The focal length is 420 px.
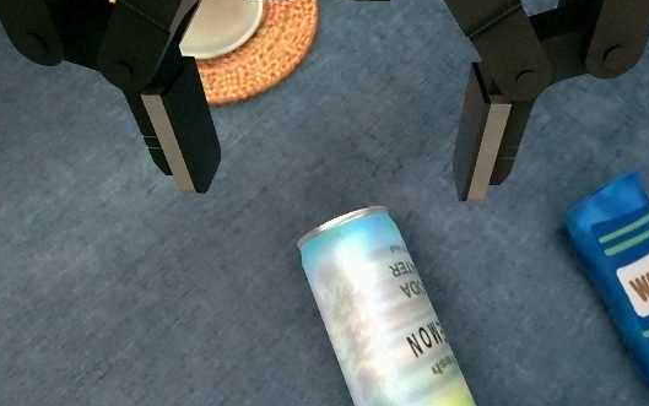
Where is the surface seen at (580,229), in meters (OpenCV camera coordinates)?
(0.159, 0.017, 0.247)

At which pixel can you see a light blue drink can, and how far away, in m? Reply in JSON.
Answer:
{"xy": [391, 324], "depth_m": 0.197}

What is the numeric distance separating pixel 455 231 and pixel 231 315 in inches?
5.78

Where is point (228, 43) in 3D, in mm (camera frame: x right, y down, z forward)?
(-63, -108, 290)

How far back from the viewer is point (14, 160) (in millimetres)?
280

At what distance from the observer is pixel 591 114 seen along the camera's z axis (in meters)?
0.290

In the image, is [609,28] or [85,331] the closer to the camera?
[609,28]

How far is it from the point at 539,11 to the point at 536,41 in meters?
0.284

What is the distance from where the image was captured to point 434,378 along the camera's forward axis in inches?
7.56

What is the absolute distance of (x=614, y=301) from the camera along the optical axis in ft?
0.782

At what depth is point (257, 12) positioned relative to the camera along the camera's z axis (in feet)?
0.977

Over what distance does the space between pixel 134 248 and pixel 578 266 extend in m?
0.277

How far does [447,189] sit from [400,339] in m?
0.117

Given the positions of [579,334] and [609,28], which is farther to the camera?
[579,334]

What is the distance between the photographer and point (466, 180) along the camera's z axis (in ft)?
0.392

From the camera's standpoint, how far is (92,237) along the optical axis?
0.872 feet

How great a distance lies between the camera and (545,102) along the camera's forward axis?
293 millimetres
